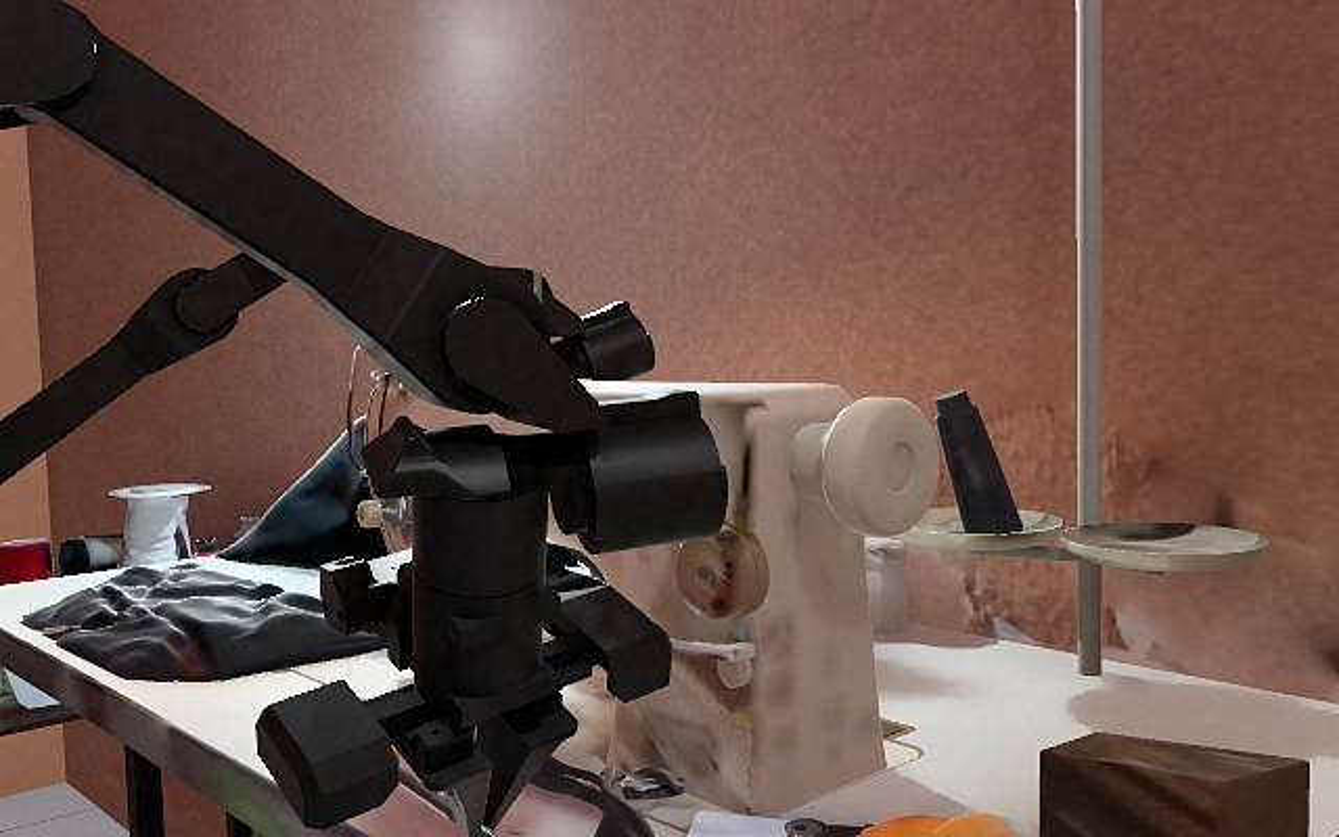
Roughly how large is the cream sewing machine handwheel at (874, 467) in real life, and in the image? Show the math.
True span ≈ 7.6 cm
Edges: (789, 467), (939, 467)
Span in the image = 939 - 789 = 150 px
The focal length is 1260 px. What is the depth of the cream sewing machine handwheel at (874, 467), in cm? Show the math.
Distance from the camera = focal length × true span / span in the image = 1260 × 7.6 / 150 = 63.8 cm
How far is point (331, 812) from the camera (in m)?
0.506
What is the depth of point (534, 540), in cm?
52.0
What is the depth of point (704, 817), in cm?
63.6
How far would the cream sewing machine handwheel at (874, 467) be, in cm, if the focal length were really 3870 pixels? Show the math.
Distance from the camera = focal length × true span / span in the image = 3870 × 7.6 / 150 = 196.1 cm
